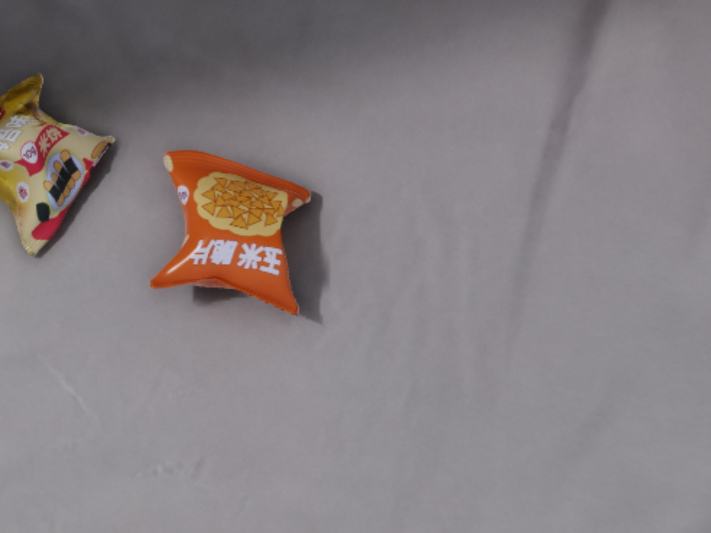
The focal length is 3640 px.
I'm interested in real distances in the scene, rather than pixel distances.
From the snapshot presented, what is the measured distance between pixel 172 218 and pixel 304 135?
9.4 centimetres

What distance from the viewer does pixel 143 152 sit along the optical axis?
2.17 m

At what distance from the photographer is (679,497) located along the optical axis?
2.08 metres

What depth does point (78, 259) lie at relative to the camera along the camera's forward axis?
84.43 inches

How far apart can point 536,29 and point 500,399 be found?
0.773 ft

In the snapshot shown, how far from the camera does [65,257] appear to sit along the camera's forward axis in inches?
84.43

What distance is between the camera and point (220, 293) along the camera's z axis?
2.14 m

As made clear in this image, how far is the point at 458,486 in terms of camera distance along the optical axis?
209.5cm

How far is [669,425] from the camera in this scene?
2.10 meters

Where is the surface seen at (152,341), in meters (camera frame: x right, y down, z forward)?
(-0.119, 0.044, 2.131)

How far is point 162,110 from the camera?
85.55 inches

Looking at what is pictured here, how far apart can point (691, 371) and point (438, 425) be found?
150 millimetres

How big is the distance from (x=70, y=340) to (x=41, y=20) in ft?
0.66

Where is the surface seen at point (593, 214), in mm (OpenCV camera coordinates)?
(141, -31, 2152)

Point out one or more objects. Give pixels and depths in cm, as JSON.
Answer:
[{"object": "yellow snack bag", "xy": [31, 185], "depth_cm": 213.0}, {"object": "orange snack bag", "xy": [250, 243], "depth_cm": 210.3}]
